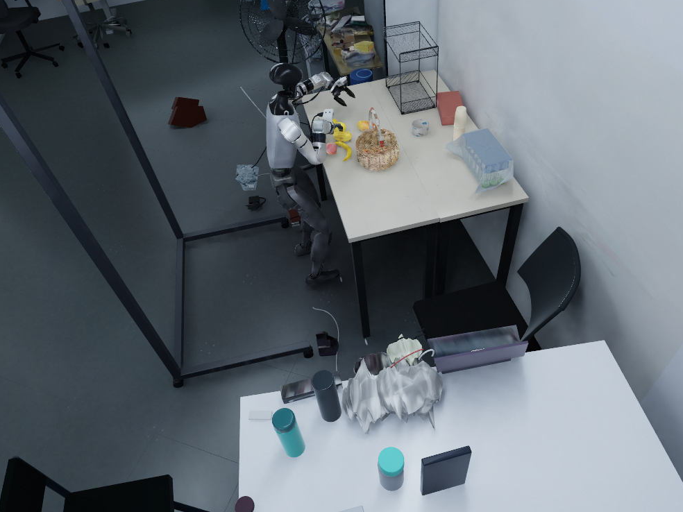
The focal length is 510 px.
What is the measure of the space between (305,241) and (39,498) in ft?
6.08

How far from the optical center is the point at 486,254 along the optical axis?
294.8 centimetres

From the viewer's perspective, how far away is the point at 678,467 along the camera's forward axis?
1.70 meters

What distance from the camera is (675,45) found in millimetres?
1313

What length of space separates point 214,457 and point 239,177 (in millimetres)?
2051

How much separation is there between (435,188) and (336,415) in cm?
115.1

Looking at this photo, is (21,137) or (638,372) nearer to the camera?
(21,137)

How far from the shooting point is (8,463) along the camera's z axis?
1566 millimetres

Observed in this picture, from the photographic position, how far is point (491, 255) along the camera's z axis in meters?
2.88

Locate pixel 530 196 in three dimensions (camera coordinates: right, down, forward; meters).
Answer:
(0.835, -0.262, 2.267)

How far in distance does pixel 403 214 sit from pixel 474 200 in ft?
1.04

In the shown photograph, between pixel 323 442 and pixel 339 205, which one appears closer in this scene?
pixel 323 442

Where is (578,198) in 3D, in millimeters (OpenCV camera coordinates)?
(880, -215, 1907)

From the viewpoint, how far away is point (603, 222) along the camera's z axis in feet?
5.88

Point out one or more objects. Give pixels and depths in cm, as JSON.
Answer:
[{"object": "blue lidded box", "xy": [482, 157], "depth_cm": 221.4}, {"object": "wicker basket", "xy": [388, 159], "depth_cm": 239.1}, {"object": "black wire rack", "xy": [401, 43], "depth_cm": 264.5}]

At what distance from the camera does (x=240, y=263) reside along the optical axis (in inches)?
125.34

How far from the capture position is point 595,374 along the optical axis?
166.5 cm
